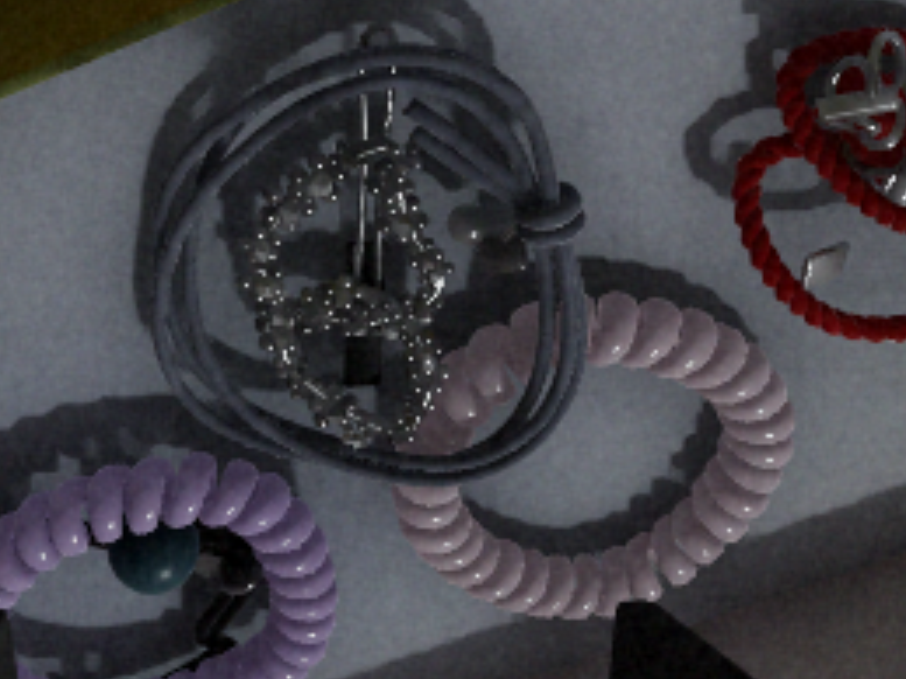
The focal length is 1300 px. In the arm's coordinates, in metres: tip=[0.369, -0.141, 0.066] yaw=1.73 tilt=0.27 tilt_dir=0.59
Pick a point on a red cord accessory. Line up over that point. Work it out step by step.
Red cord accessory: at (876, 124)
Going straight down, the gripper lands at: (258, 300)
Error right in the picture: about 0.065 m
Error up in the picture: about 0.022 m
Picture right, in the arm's axes = (cos(yaw), sin(yaw)) = (cos(1.73), sin(1.73)) = (-0.159, 0.987)
Picture up, in the arm's axes = (-sin(yaw), cos(yaw)) = (-0.987, -0.159)
Move = error right * picture right + error up * picture up = 0.065 * (-0.159, 0.987) + 0.022 * (-0.987, -0.159) = (-0.032, 0.061) m
Target = tip + move = (0.369, -0.141) + (-0.032, 0.061) = (0.337, -0.080) m
Distance to move = sqrt((-0.032)^2 + 0.061^2) = 0.069 m
Lined up to begin with (within 0.02 m)? 0.069 >= 0.02, so no
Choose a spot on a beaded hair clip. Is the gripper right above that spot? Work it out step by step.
Beaded hair clip: at (355, 288)
Going straight down, the gripper lands at: (258, 300)
Error right in the picture: about 0.012 m
Error up in the picture: about 0.000 m
Picture right, in the arm's axes = (cos(yaw), sin(yaw)) = (cos(1.73), sin(1.73)) = (-0.159, 0.987)
Picture up, in the arm's axes = (-sin(yaw), cos(yaw)) = (-0.987, -0.159)
Move = error right * picture right + error up * picture up = 0.012 * (-0.159, 0.987) + 0.000 * (-0.987, -0.159) = (-0.002, 0.012) m
Target = tip + move = (0.369, -0.141) + (-0.002, 0.012) = (0.367, -0.129) m
Distance to move = sqrt((-0.002)^2 + 0.012^2) = 0.012 m
Lined up (within 0.02 m)? 0.012 < 0.02, so yes
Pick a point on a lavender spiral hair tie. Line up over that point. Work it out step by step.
Lavender spiral hair tie: at (278, 547)
Going straight down, the gripper lands at: (258, 300)
Error right in the picture: about 0.001 m
Error up in the picture: about -0.037 m
Picture right, in the arm's axes = (cos(yaw), sin(yaw)) = (cos(1.73), sin(1.73)) = (-0.159, 0.987)
Picture up, in the arm's axes = (-sin(yaw), cos(yaw)) = (-0.987, -0.159)
Move = error right * picture right + error up * picture up = 0.001 * (-0.159, 0.987) + (-0.037) * (-0.987, -0.159) = (0.036, 0.007) m
Target = tip + move = (0.369, -0.141) + (0.036, 0.007) = (0.405, -0.134) m
Distance to move = sqrt(0.036^2 + 0.007^2) = 0.037 m
Lined up to begin with (within 0.02 m)? 0.037 >= 0.02, so no
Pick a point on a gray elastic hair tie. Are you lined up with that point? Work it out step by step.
Gray elastic hair tie: at (540, 229)
Going straight down, the gripper lands at: (258, 300)
Error right in the picture: about 0.030 m
Error up in the picture: about 0.013 m
Picture right, in the arm's axes = (cos(yaw), sin(yaw)) = (cos(1.73), sin(1.73)) = (-0.159, 0.987)
Picture up, in the arm's axes = (-sin(yaw), cos(yaw)) = (-0.987, -0.159)
Move = error right * picture right + error up * picture up = 0.030 * (-0.159, 0.987) + 0.013 * (-0.987, -0.159) = (-0.018, 0.028) m
Target = tip + move = (0.369, -0.141) + (-0.018, 0.028) = (0.351, -0.113) m
Distance to move = sqrt((-0.018)^2 + 0.028^2) = 0.033 m
Lined up (within 0.02 m)? 0.033 >= 0.02, so no
